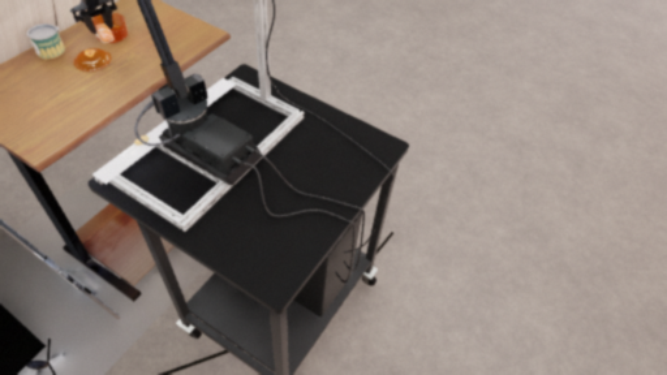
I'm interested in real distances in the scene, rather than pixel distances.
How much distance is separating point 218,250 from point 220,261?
2.4 cm

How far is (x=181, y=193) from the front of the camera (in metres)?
1.022

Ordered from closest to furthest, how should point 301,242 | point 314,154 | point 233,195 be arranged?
point 301,242 < point 233,195 < point 314,154

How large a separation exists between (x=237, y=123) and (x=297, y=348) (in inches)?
25.28

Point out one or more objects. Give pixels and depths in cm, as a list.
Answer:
- clear orange cover [99,57]: 119.3 cm
- grey can lid [44,34]: 118.4 cm

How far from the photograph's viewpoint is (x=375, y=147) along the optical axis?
3.737 ft

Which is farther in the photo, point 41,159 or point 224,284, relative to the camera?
point 224,284

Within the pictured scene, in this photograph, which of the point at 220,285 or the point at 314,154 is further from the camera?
the point at 220,285

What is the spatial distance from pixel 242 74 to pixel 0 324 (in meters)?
0.912

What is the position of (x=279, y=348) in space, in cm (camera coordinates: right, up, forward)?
(-11.8, -35.0, 106.0)

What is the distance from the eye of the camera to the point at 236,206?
1009 mm

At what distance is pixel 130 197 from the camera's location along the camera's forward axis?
1007mm

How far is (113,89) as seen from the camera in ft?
3.775

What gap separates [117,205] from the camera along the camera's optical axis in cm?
99.3

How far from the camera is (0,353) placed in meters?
1.321

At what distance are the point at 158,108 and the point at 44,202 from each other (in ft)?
2.058

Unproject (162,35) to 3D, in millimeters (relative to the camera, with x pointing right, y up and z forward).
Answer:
(-322, 285, 914)

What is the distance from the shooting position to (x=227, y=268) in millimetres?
918
